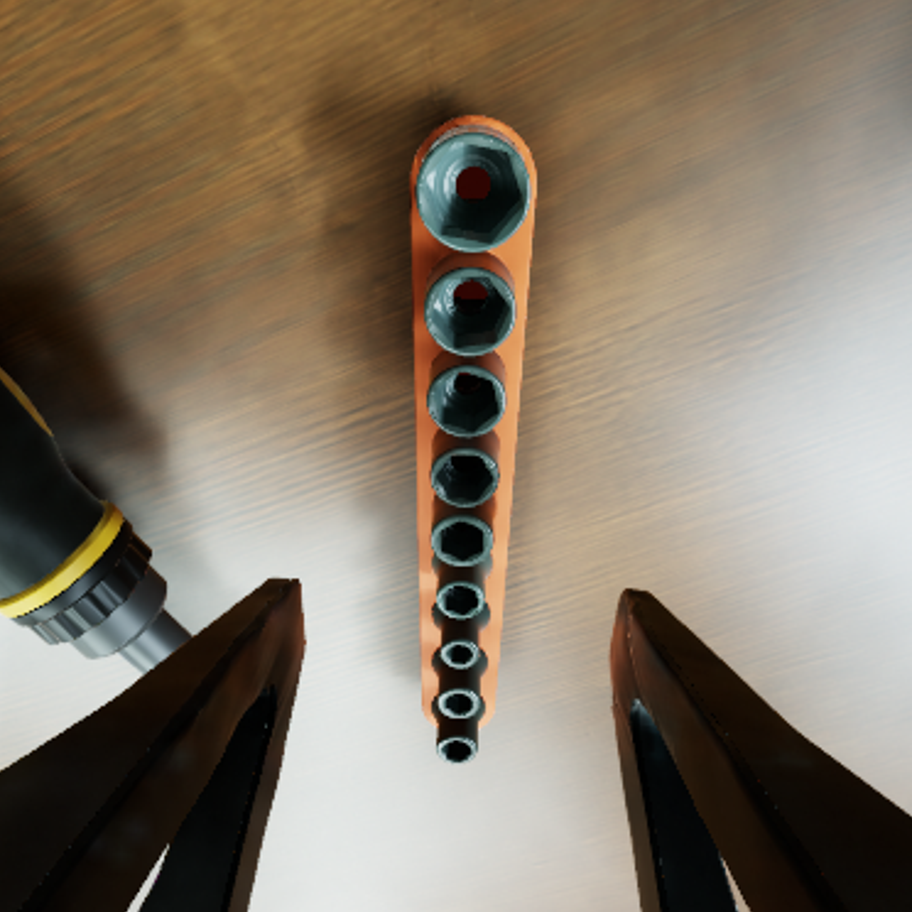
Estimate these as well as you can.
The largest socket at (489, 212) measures 15 millimetres across.
